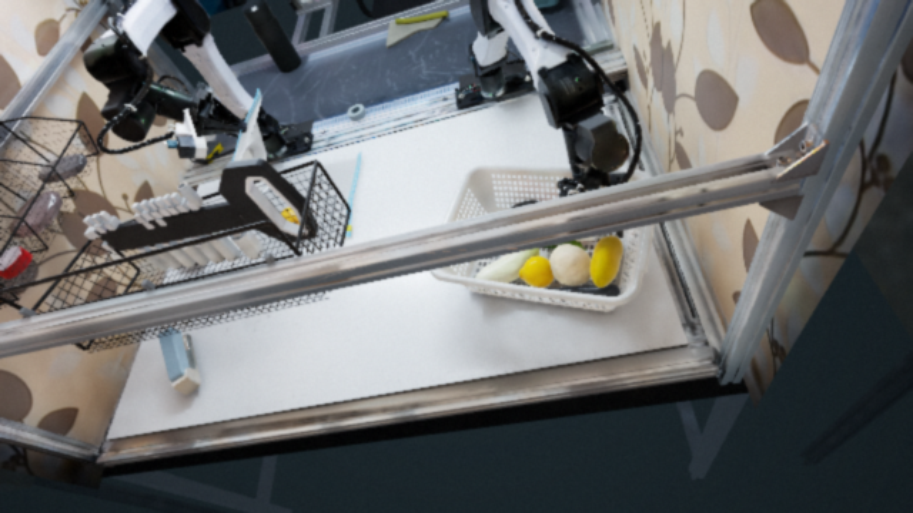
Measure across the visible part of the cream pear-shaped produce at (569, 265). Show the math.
Actual size ≈ 6.8 cm
Edge pixels: (569, 244), (569, 284)
Size in the image = 284 − 244 = 40 px
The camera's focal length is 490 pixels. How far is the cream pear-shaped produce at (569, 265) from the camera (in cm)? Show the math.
Distance = focal length × actual size ÷ size in the image = 490 × 6.8 ÷ 40 = 83.3 cm
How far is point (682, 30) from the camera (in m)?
0.718
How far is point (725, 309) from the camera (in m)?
0.797
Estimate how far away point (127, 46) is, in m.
0.847
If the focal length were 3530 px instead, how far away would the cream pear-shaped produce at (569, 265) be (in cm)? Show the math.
Distance = focal length × actual size ÷ size in the image = 3530 × 6.8 ÷ 40 = 600.1 cm
